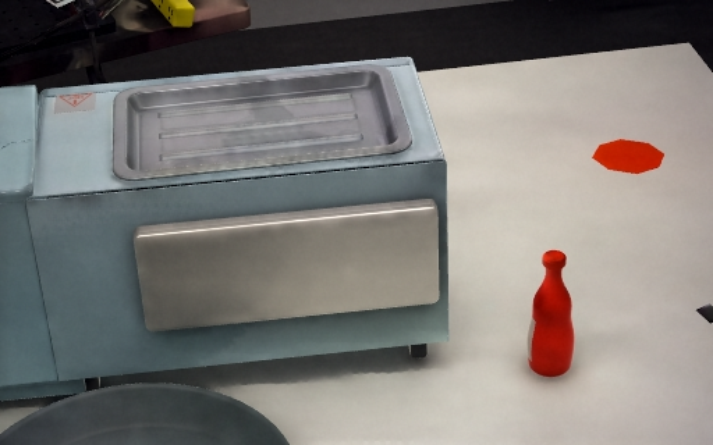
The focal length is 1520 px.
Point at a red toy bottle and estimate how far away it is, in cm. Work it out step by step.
Location: (552, 326)
Edges: (531, 313), (570, 313)
Apparent size = 570 - 531 = 39 px
Actual size ~ 3.1 cm
Depth = focal length * actual size / apparent size = 1520 * 3.1 / 39 = 120.8 cm
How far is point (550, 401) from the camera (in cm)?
122.9
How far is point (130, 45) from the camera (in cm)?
180.7
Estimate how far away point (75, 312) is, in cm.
119.0
